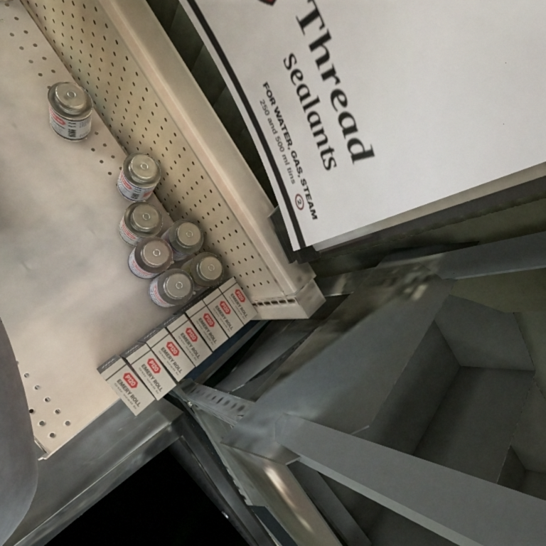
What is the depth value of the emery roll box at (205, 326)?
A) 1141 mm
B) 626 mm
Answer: B
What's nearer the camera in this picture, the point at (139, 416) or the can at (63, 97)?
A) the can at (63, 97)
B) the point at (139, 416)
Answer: A
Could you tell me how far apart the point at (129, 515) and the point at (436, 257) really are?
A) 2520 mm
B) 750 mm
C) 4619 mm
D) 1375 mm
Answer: D
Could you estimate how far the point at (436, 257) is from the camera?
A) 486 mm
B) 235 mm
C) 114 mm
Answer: A
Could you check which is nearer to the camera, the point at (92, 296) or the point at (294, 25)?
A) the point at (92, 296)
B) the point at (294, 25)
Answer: B
